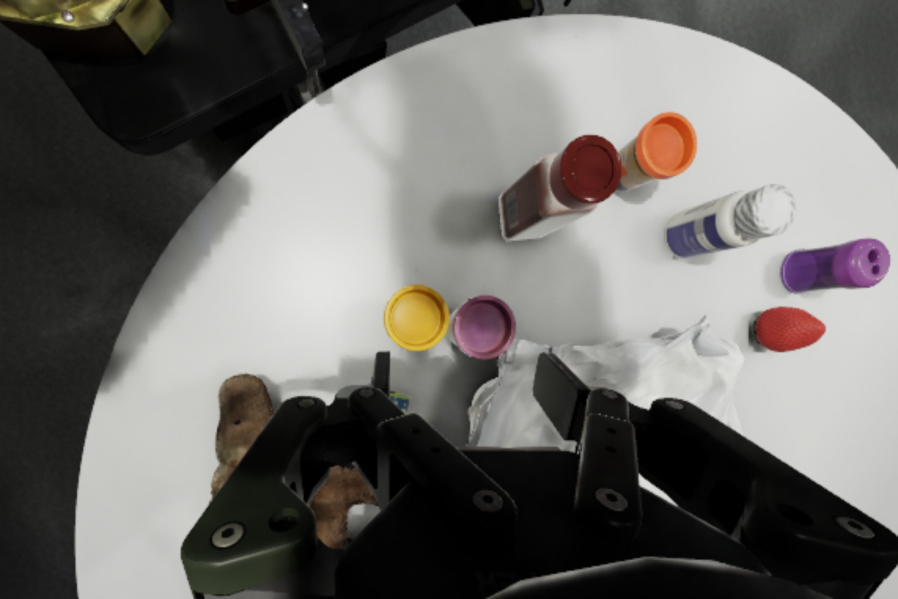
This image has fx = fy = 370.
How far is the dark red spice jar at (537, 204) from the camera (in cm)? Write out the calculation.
Real span ≈ 5.1 cm
Endpoints: (518, 179), (556, 229)
Span in the image = √((556 - 518)² + (229 - 179)²) = 63 px
Depth = focal length × real span / span in the image = 370 × 5.1 / 63 = 30.0 cm
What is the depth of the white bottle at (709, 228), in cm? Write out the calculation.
Real span ≈ 4.5 cm
Endpoints: (704, 203), (714, 252)
Span in the image = √((714 - 704)² + (252 - 203)²) = 50 px
Depth = focal length × real span / span in the image = 370 × 4.5 / 50 = 33.3 cm
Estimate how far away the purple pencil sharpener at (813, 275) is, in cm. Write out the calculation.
Real span ≈ 4.2 cm
Endpoints: (810, 248), (815, 290)
Span in the image = √((815 - 810)² + (290 - 248)²) = 42 px
Depth = focal length × real span / span in the image = 370 × 4.2 / 42 = 37.0 cm
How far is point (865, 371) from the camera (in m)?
0.417
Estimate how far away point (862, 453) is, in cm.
42.5
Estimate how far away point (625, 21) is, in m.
0.346
